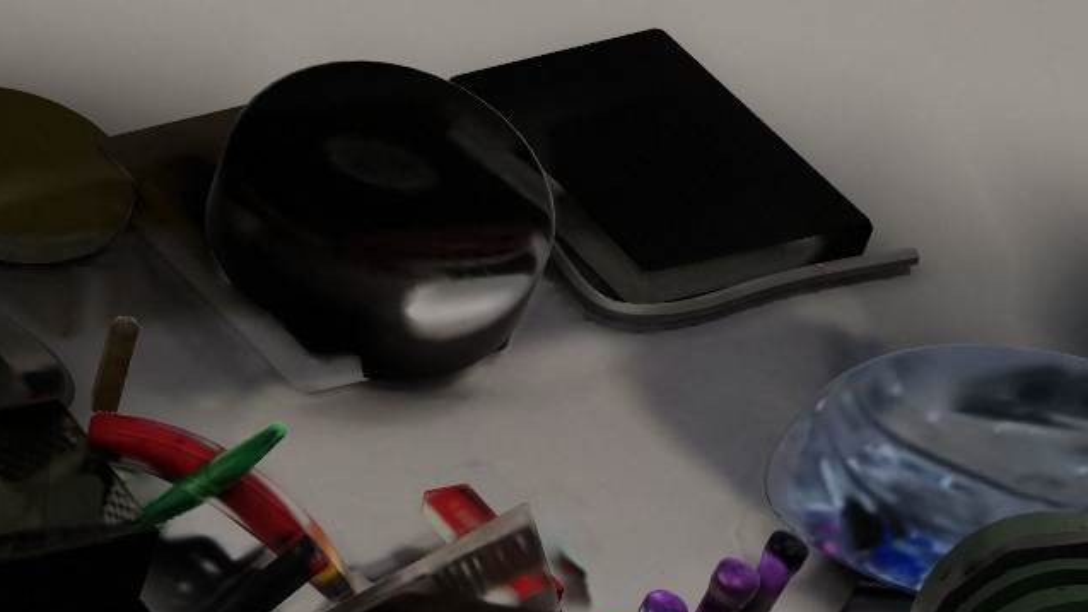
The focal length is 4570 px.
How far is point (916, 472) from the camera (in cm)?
132.5
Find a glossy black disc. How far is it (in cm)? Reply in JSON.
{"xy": [316, 197], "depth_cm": 131.8}
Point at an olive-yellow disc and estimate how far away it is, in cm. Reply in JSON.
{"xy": [2, 166], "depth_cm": 133.5}
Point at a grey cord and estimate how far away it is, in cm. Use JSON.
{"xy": [846, 270], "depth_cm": 142.8}
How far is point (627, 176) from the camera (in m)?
1.417
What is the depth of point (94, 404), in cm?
116.3
